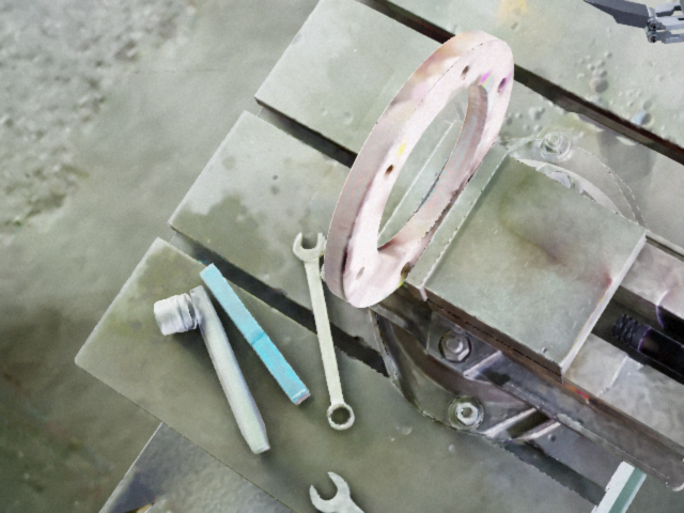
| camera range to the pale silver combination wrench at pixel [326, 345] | 1.36 m. |
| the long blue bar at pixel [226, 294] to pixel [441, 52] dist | 0.44 m. |
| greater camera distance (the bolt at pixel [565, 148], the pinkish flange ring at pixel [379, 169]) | The bolt. |
